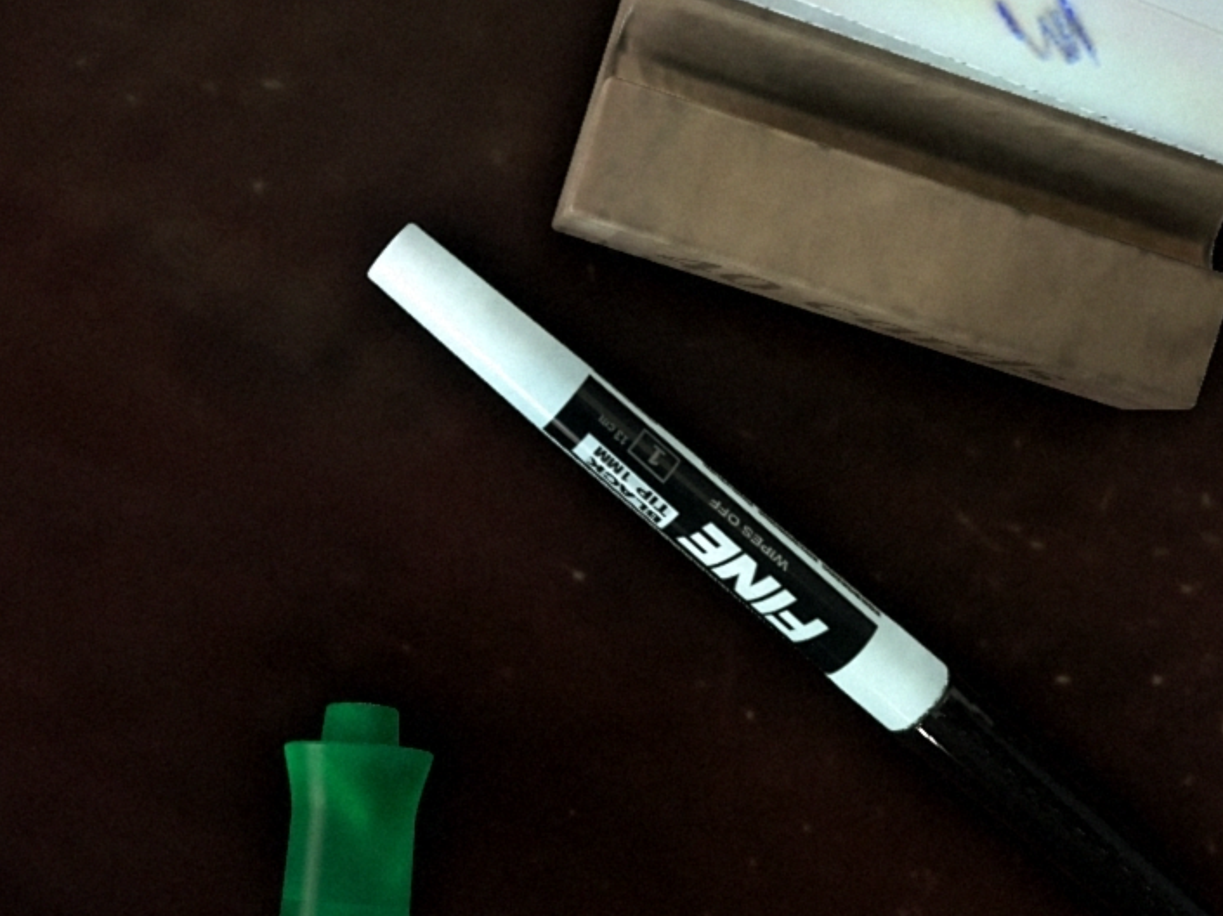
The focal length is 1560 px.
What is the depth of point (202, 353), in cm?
20.0
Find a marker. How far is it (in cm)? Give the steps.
Position in the image: (863, 670)
Edges: (386, 248), (929, 707)
Size in the image = √((929 - 386)² + (707 - 248)²) = 711 px
Actual size ≈ 8.9 cm
Distance from the camera = focal length · actual size / size in the image = 1560 · 8.9 / 711 = 19.5 cm
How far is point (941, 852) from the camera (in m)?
0.208
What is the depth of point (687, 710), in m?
0.205
